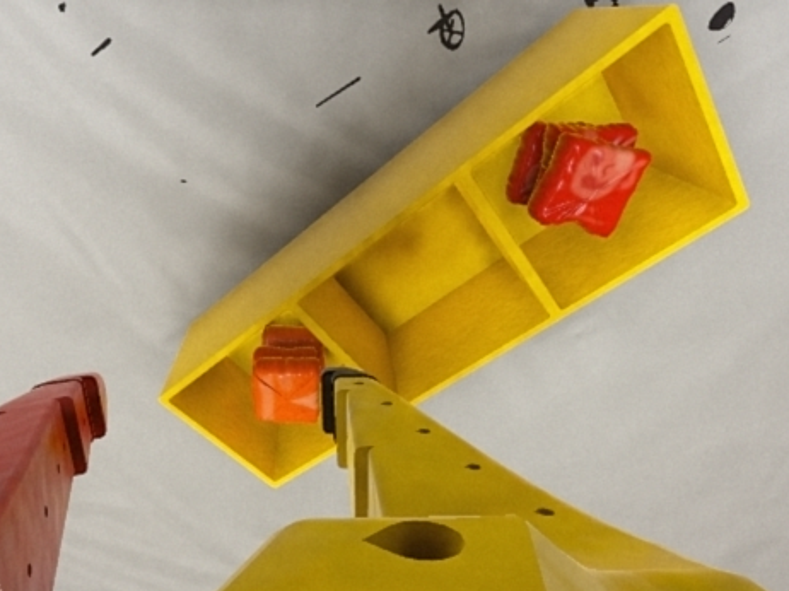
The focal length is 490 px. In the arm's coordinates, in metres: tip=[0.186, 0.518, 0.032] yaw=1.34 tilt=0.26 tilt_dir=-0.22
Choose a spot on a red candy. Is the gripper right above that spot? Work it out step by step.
Red candy: at (593, 178)
Going straight down, the gripper lands at: (280, 248)
Error right in the picture ≈ 0.076 m
Error up in the picture ≈ 0.030 m
Picture right, in the arm's axes = (cos(yaw), sin(yaw)) = (cos(1.34), sin(1.34)) = (0.229, 0.973)
Picture up, in the arm's axes = (-sin(yaw), cos(yaw)) = (-0.973, 0.229)
Move = error right × picture right + error up × picture up = 0.076 × (0.229, 0.973) + 0.030 × (-0.973, 0.229) = (-0.012, 0.081) m
Target = tip + move = (0.186, 0.518) + (-0.012, 0.081) = (0.174, 0.599) m
Length of the move = √((-0.012)² + 0.081²) = 0.082 m
Lined up (within 0.02 m)? 0.082 ≥ 0.02, so no
